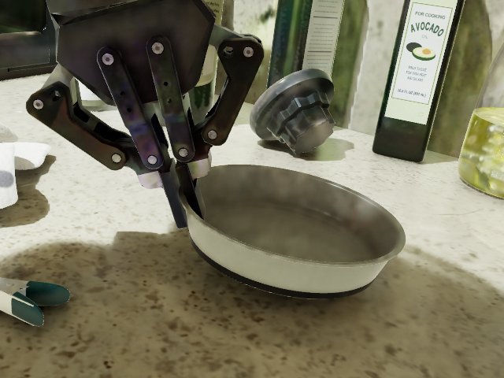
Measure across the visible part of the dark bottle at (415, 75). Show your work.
True size: about 5.3 cm
Edge pixels: (389, 69), (443, 82)
Size in the image = sqrt((443 - 389)^2 + (82 - 69)^2) = 56 px
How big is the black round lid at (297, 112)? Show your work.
True size: about 8.7 cm
Edge pixels: (271, 140), (331, 79)
Size in the image = sqrt((331 - 271)^2 + (140 - 79)^2) = 86 px
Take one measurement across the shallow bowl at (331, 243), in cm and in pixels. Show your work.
True size: about 11.2 cm
Edge pixels: (185, 209), (394, 257)
Size in the image = sqrt((394 - 185)^2 + (257 - 209)^2) = 214 px
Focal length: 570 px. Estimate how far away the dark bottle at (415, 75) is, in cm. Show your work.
Depth = focal length * true size / size in the image = 570 * 5.3 / 56 = 53.9 cm
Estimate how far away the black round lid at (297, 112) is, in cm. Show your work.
Depth = focal length * true size / size in the image = 570 * 8.7 / 86 = 57.7 cm
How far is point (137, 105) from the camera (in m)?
0.294
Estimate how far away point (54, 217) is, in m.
0.384
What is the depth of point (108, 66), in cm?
28.5
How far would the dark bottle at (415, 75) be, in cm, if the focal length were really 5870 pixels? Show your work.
Depth = focal length * true size / size in the image = 5870 * 5.3 / 56 = 555.6 cm
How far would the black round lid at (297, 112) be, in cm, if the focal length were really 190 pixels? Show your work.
Depth = focal length * true size / size in the image = 190 * 8.7 / 86 = 19.2 cm
